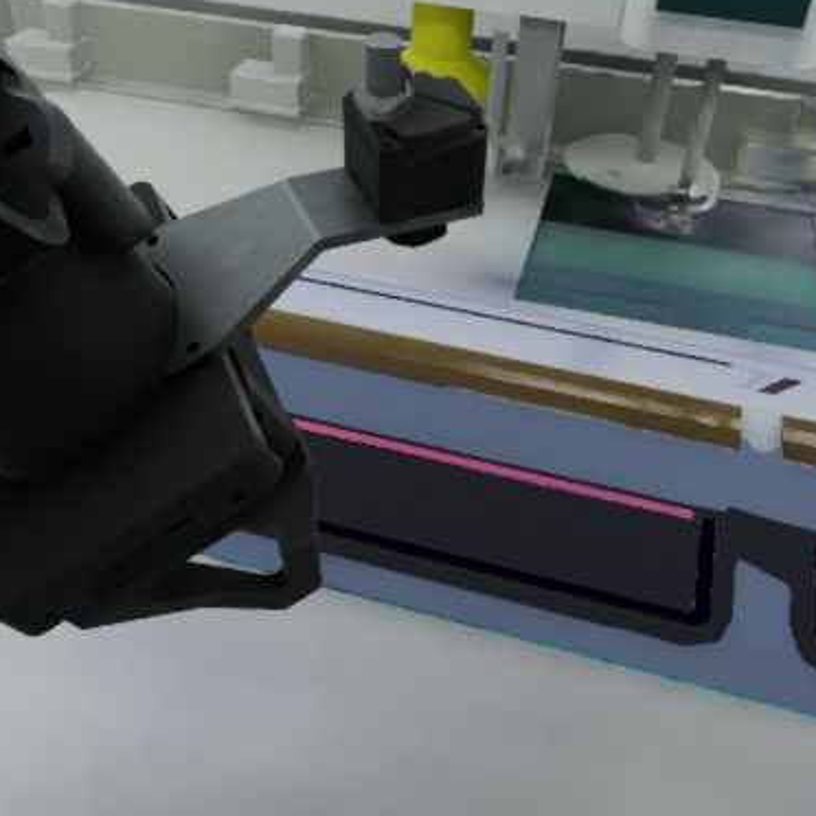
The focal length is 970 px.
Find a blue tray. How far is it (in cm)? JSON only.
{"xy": [503, 477], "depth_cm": 46.2}
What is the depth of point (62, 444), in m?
0.194
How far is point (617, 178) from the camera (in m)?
0.694
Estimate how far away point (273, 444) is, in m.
0.212
